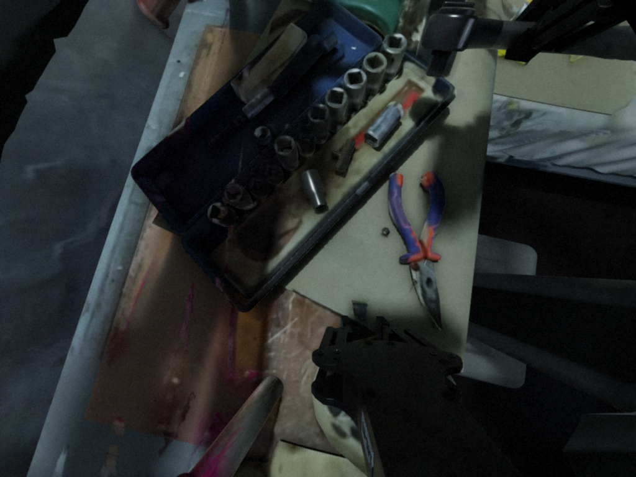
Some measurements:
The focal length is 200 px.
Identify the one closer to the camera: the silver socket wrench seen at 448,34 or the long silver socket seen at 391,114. silver socket wrench
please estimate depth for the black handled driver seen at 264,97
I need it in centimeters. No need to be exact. 23
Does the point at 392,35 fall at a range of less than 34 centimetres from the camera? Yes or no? yes
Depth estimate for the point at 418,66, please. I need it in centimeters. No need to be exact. 23
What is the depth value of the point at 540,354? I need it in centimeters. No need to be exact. 35
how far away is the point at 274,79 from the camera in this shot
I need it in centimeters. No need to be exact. 23
